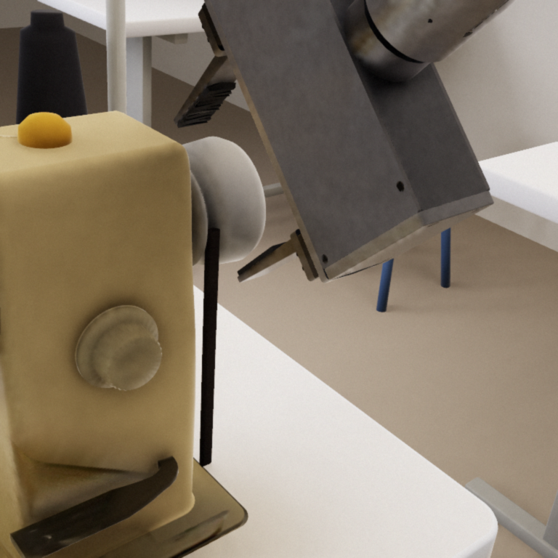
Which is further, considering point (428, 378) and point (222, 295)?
point (222, 295)

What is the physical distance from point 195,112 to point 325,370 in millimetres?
1509

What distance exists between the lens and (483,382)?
6.416 ft

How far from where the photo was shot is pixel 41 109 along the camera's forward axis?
0.64 metres

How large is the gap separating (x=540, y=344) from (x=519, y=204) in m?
1.09

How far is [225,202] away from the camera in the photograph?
0.47m

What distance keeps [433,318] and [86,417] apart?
1847 mm

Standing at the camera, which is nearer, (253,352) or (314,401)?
(314,401)

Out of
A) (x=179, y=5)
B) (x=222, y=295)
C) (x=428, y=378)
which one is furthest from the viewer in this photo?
(x=222, y=295)

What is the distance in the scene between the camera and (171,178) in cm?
42.5

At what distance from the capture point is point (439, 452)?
1.71m

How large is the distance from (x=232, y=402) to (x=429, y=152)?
0.34 m

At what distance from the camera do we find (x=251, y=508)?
53.3 cm

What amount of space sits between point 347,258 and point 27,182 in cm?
15.3

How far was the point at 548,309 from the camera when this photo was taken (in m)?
2.31

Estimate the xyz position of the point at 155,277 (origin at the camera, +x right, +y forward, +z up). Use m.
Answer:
(-0.067, 0.439, 0.001)

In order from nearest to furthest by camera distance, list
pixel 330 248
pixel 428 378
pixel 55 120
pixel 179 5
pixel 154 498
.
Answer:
pixel 330 248
pixel 55 120
pixel 154 498
pixel 428 378
pixel 179 5

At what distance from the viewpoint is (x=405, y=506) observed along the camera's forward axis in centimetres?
54.6

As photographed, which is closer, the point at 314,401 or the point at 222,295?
the point at 314,401

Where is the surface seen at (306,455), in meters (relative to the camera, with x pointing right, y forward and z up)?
(0.020, 0.583, -0.128)

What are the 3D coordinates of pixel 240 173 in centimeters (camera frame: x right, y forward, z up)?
(-2.2, 47.5, 6.2)

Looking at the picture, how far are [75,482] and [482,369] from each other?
5.503ft

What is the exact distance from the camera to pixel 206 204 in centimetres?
47.0
